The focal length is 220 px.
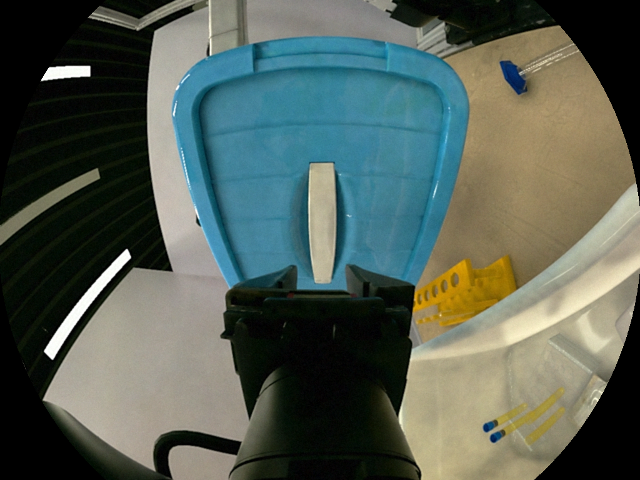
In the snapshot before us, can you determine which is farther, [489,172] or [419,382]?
[489,172]

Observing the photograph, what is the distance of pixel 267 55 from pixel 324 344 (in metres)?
0.169

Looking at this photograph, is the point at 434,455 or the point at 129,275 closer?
the point at 434,455

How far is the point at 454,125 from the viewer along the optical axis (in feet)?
0.430

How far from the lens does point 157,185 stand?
634 millimetres

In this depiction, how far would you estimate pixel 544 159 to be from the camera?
0.164 metres

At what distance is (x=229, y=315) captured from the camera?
8.4 cm

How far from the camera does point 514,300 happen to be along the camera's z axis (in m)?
0.081

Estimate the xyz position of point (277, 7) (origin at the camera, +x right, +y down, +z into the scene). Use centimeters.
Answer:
(-12.0, -66.2, 37.3)

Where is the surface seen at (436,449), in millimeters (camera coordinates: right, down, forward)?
(146, 262, 161)

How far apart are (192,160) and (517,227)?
1.303ft

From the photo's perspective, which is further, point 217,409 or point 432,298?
point 217,409

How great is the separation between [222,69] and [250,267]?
0.645 ft

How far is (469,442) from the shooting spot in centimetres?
15.4

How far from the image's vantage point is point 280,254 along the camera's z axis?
0.226 metres

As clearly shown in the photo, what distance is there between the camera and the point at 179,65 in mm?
439
